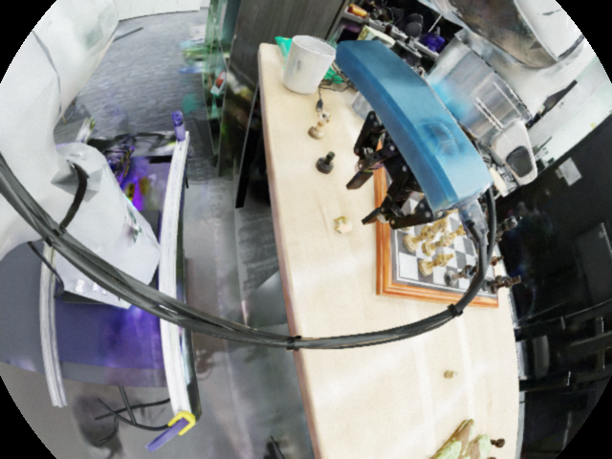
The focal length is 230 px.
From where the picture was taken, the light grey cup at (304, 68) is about 0.397 m away.
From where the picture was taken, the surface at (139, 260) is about 0.271 m away.
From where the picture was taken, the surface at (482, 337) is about 0.367 m away.
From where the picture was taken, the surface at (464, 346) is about 0.341 m away.
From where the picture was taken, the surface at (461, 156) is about 0.096 m away.
